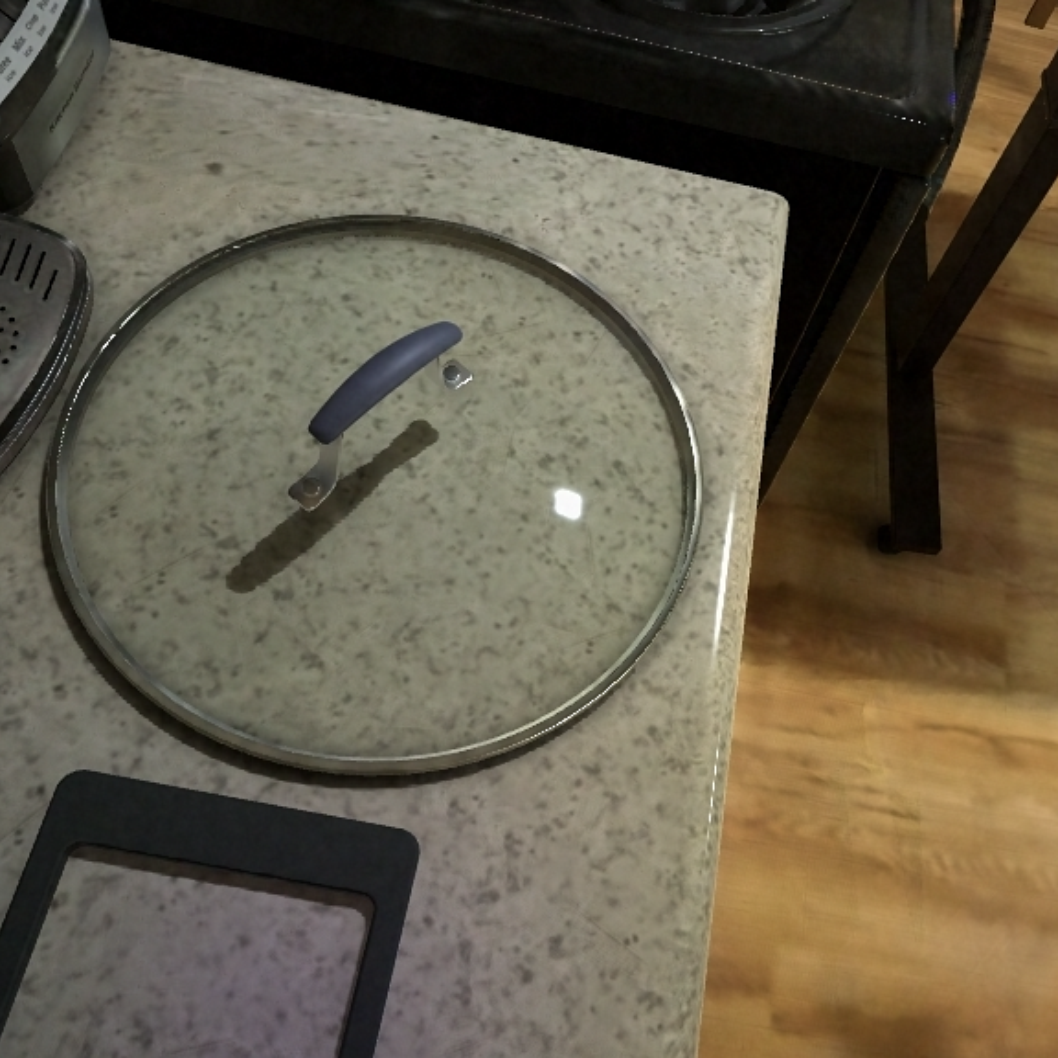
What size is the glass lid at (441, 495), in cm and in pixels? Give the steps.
Actual size ≈ 30.7 cm
Endpoints: (45, 495), (703, 495)
Apparent size = 703 - 45 = 658 px
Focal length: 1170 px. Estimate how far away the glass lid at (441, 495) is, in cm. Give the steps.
Distance = focal length × actual size / apparent size = 1170 × 30.7 / 658 = 54.6 cm
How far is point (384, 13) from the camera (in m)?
0.663
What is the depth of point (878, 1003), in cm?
134.3
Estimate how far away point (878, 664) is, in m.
1.547
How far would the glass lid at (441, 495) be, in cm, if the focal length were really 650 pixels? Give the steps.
Distance = focal length × actual size / apparent size = 650 × 30.7 / 658 = 30.3 cm
